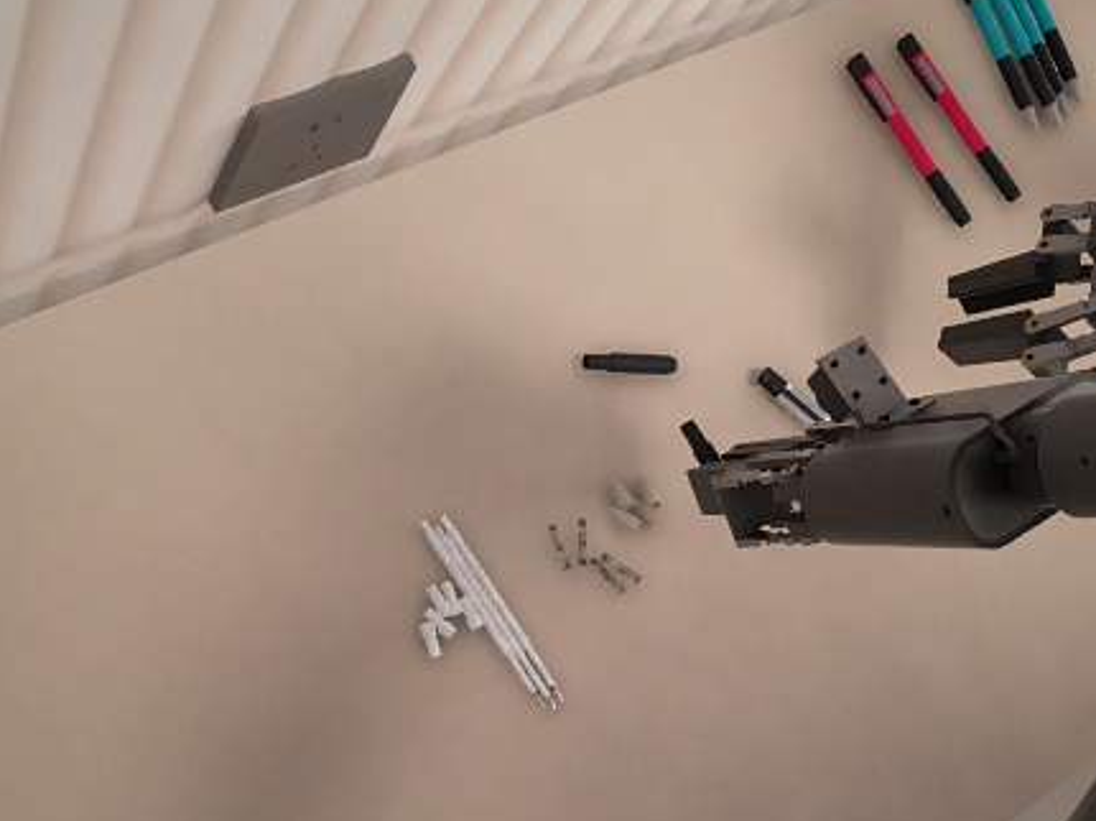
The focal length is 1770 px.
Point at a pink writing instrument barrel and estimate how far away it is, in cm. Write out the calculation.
Position in the image: (883, 98)
Edge pixels: (851, 56), (927, 173)
Apparent size = √((927 − 851)² + (173 − 56)²) = 140 px
True size ≈ 8.2 cm
Distance from the camera = focal length × true size / apparent size = 1770 × 8.2 / 140 = 103.7 cm
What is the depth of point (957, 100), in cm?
106.1
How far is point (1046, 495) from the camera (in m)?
0.66
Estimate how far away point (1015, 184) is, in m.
1.06
